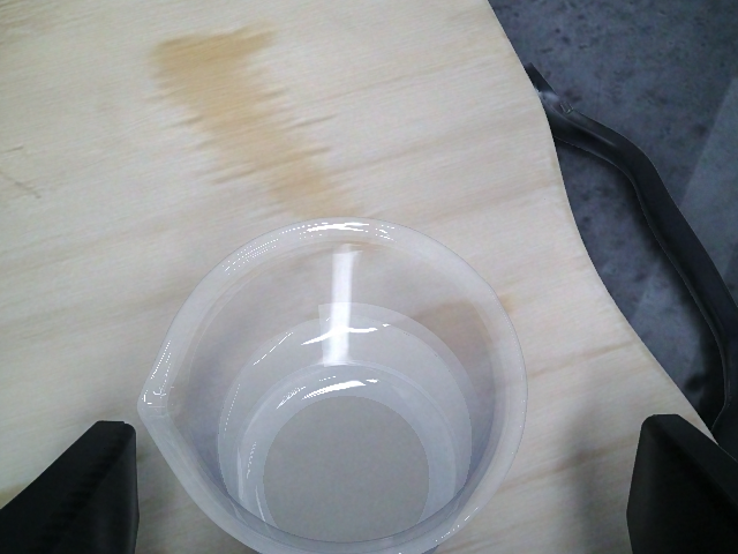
Q1. How far away does point [60, 167] sit from the point where this was shot? I need it in centimeters. No need to be exact.
A1. 20 centimetres.

Q2. What's the as-the-crow-flies distance from the clear beaker seen at [265, 423] to point [593, 46]? I need it in centimeters. No need to be exact.
A2. 15 centimetres.

Q3. Of the clear beaker seen at [265, 423] and point [592, 426], which one is farther from the camera?
A3. Point [592, 426].

Q4. Can you tell how far point [593, 46] is from the camera? I need it in centimeters. No need to be exact.
A4. 24 centimetres.

Q5. Judging from the image, how far is point [645, 237] from point [314, 91]? I need it in centimeters. No need to be exact.
A5. 9 centimetres.

